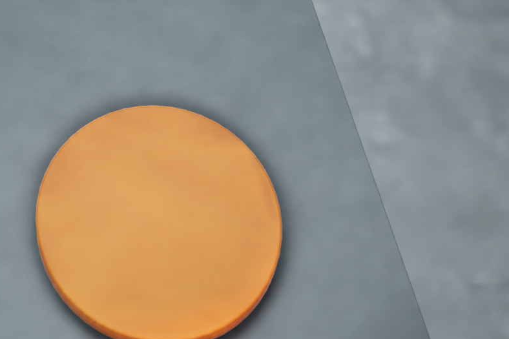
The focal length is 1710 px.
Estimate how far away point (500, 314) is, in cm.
141.4
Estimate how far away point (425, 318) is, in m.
1.411
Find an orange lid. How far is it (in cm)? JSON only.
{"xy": [197, 243], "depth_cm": 46.4}
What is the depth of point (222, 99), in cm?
48.8
